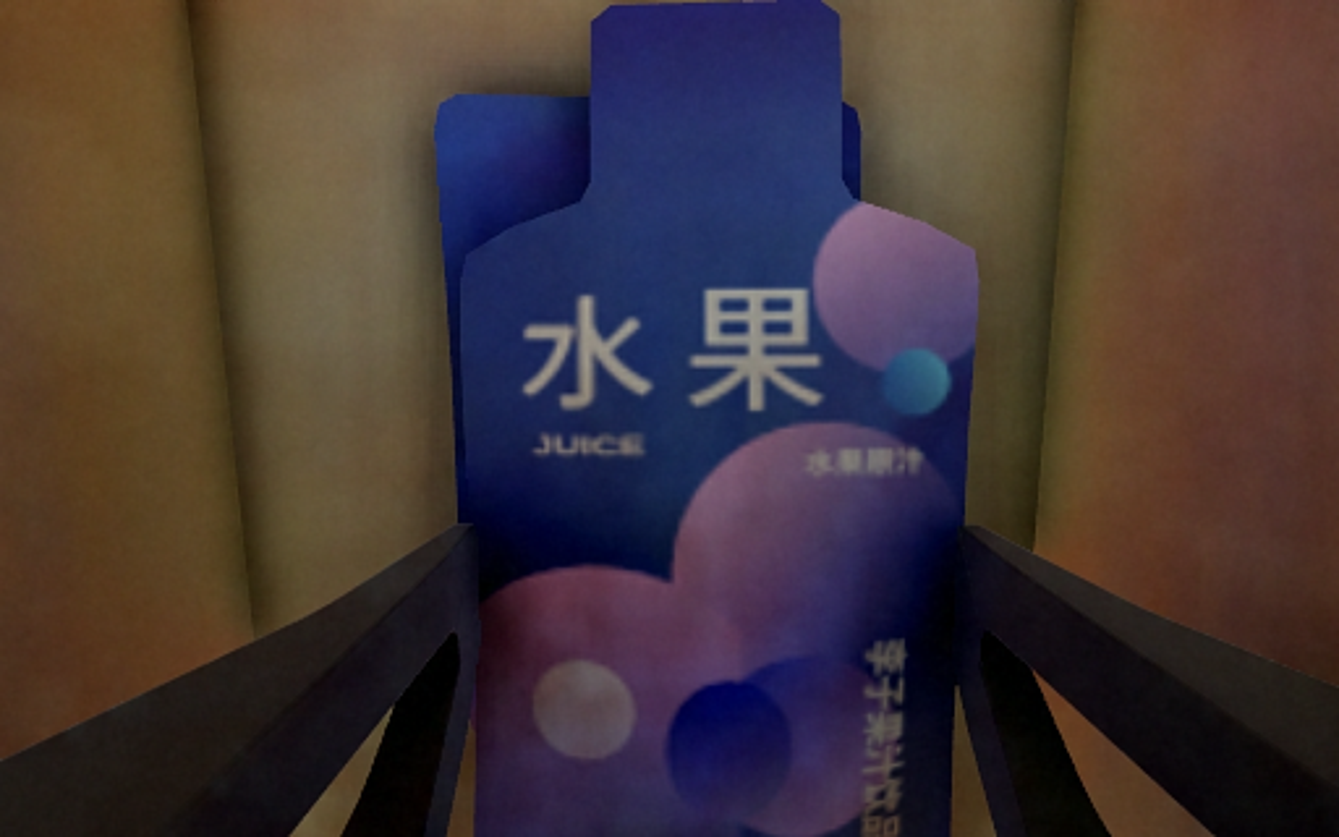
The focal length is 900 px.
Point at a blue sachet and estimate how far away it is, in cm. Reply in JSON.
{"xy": [817, 349], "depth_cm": 11.4}
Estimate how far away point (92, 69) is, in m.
0.118
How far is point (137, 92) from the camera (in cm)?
12.8
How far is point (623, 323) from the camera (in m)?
0.115
